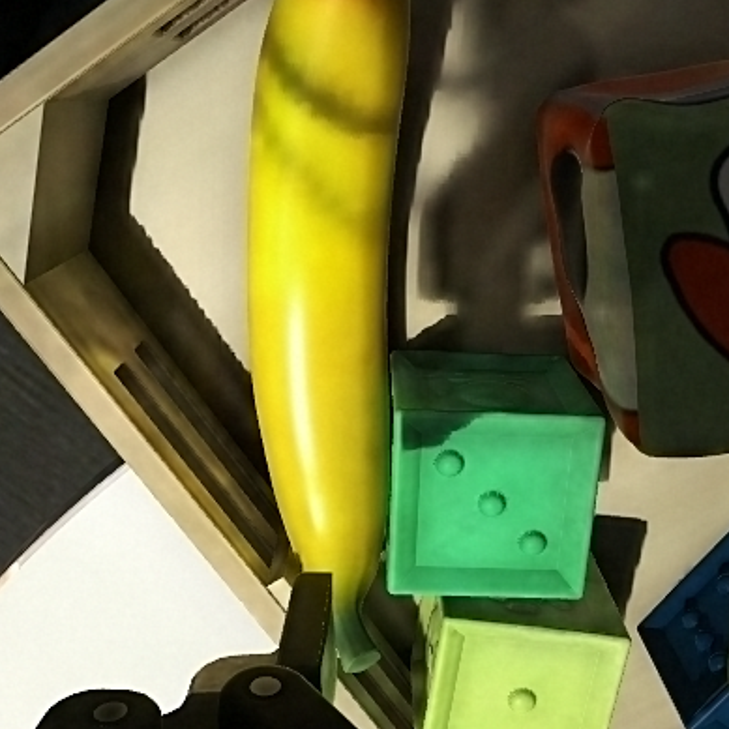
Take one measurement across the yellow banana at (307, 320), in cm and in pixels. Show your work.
Real size ~ 3.7 cm
Opposite edges: (247, 318), (385, 324)
Size in the image = sqrt((385 - 247)**2 + (324 - 318)**2) = 138 px
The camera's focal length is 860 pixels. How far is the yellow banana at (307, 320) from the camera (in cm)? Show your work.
Distance = focal length * real size / size in the image = 860 * 3.7 / 138 = 23.1 cm
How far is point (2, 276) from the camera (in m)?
0.205
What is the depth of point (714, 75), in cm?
19.7
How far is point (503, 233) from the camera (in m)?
0.251
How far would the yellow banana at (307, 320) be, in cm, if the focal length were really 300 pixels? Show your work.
Distance = focal length * real size / size in the image = 300 * 3.7 / 138 = 8.0 cm
